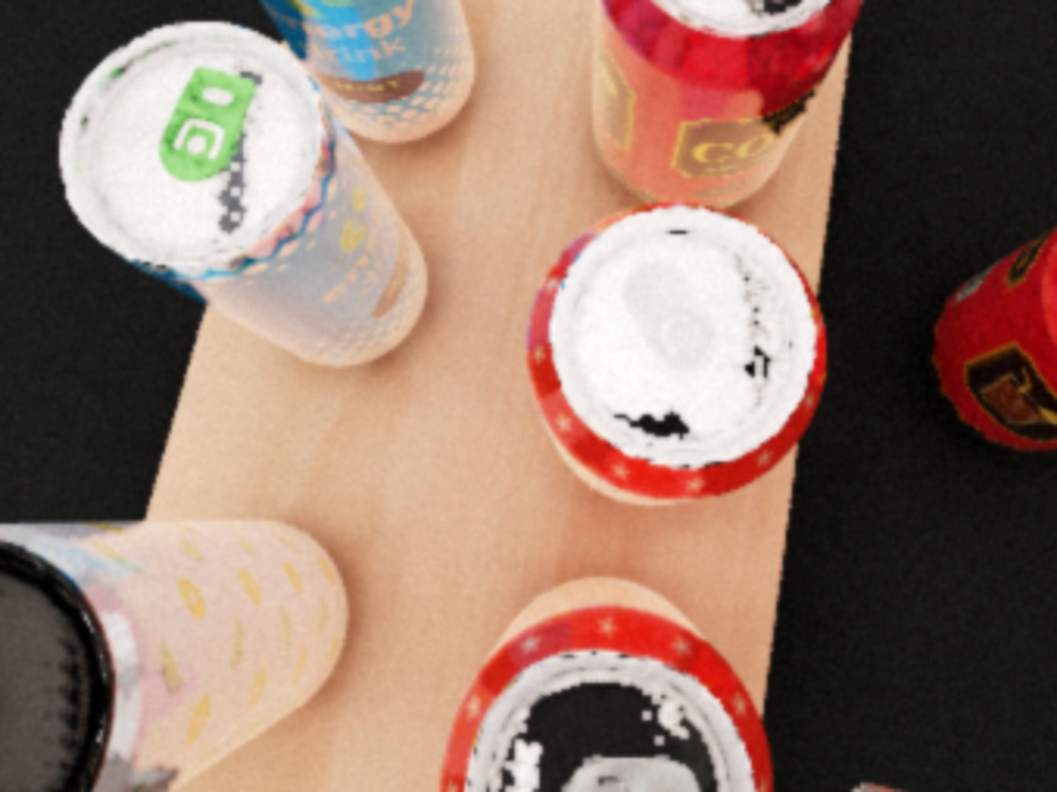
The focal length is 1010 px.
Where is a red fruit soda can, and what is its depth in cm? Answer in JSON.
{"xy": [675, 347], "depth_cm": 20.6}
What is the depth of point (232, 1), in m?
0.40
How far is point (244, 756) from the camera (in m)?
0.29
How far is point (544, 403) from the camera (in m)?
0.21
